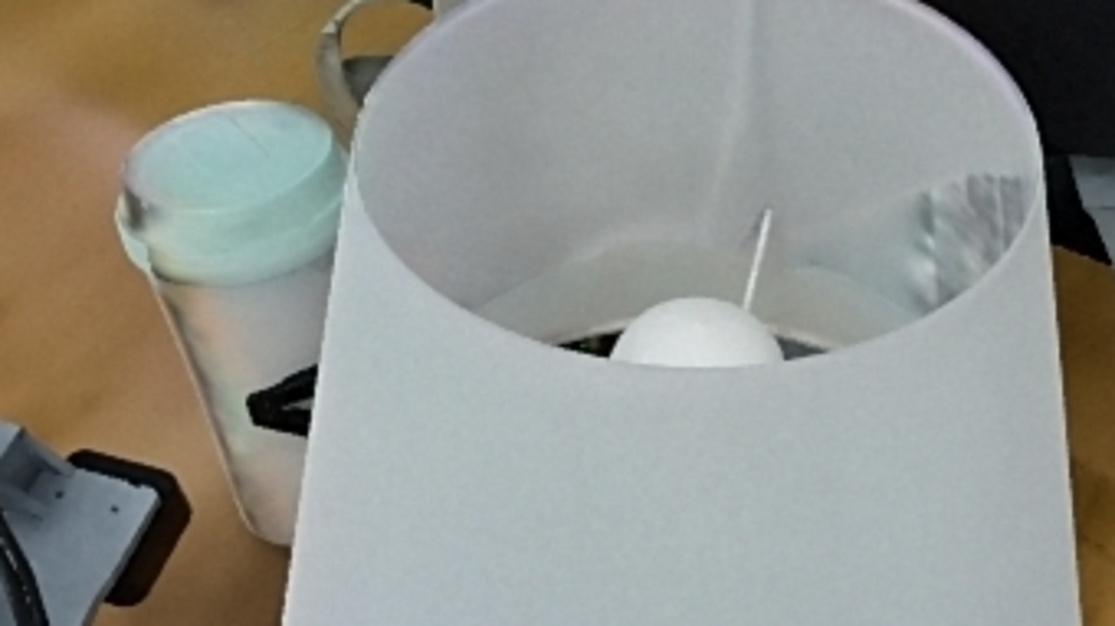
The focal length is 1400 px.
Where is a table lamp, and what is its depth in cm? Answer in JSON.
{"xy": [818, 581], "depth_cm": 26.4}
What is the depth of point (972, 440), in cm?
27.2
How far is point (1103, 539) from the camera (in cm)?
67.1
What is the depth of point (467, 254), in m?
0.404
